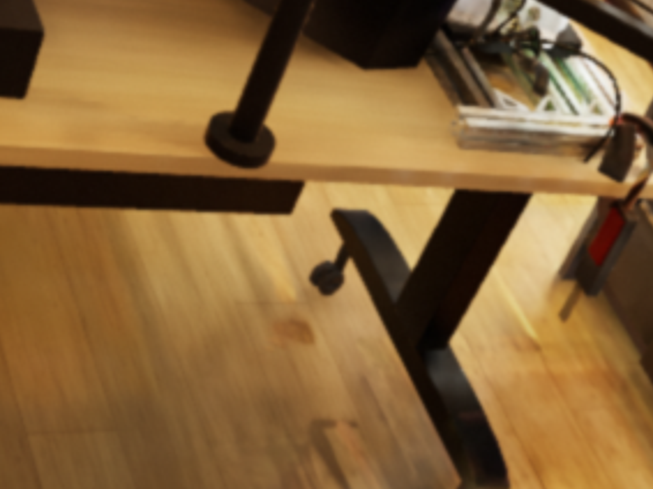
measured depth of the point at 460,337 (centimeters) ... 292
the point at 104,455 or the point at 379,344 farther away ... point at 379,344
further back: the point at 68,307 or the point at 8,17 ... point at 68,307
